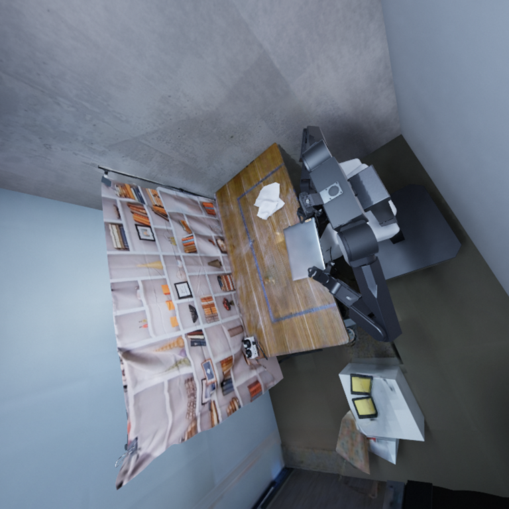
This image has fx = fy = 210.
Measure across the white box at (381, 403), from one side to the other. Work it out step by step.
True span: about 47.6 cm
Edge pixels: (355, 417), (410, 390)
Span in pixels = sqrt((410 - 355)^2 + (417 - 390)^2) = 61 px
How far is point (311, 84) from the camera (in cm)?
130.1
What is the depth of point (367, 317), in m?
0.846
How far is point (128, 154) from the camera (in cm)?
143.3
